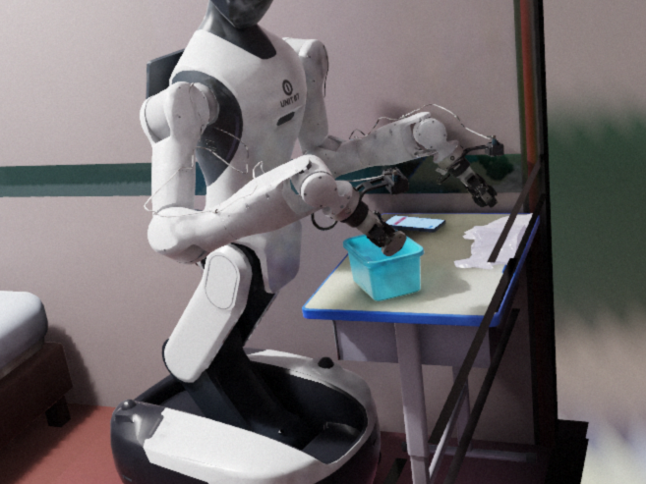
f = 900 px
point (349,235) camera distance	2.69 m
point (222,185) depth value	2.17 m
the smartphone located at (402,224) camera distance	2.48 m
distance from camera to point (137,52)	2.70 m
distance camera to point (286,144)	2.18 m
estimated depth of point (133,79)	2.74 m
point (121,151) camera depth	2.86 m
depth at point (339,117)	2.56 m
